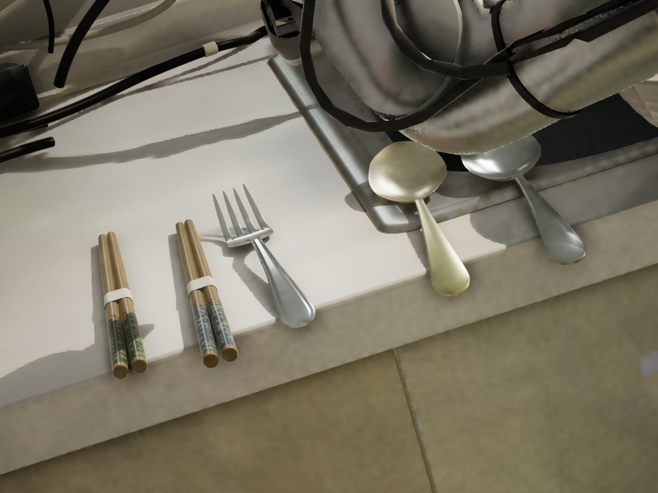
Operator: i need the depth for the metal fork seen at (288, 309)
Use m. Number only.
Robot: 1.35
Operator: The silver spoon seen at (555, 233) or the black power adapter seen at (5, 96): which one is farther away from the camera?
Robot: black power adapter
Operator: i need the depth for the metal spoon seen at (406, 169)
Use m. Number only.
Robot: 1.49
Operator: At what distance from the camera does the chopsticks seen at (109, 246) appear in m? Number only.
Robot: 1.52
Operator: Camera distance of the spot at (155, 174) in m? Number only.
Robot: 1.65
